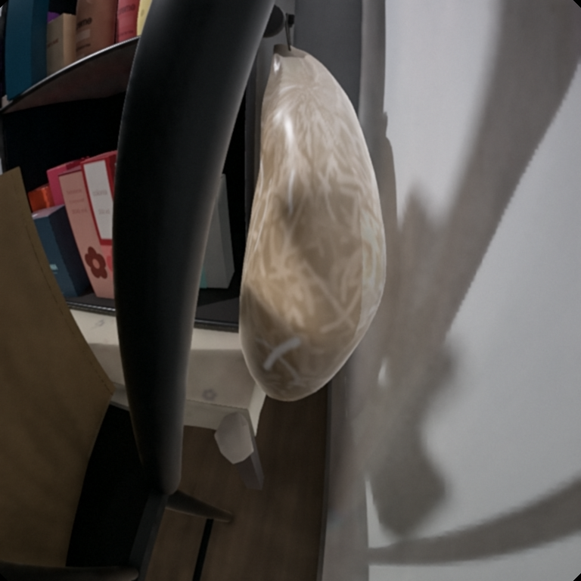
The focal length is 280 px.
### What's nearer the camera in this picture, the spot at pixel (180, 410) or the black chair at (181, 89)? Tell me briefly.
The black chair at (181, 89).

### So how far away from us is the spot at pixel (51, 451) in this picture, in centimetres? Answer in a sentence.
The spot at pixel (51, 451) sits about 13 centimeters away.

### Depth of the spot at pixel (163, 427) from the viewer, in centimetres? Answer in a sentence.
The camera is 12 centimeters from the spot at pixel (163, 427).

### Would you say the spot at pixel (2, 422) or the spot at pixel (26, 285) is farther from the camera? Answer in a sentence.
The spot at pixel (26, 285) is further.

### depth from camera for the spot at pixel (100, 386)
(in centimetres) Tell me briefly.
About 22 centimeters from the camera.

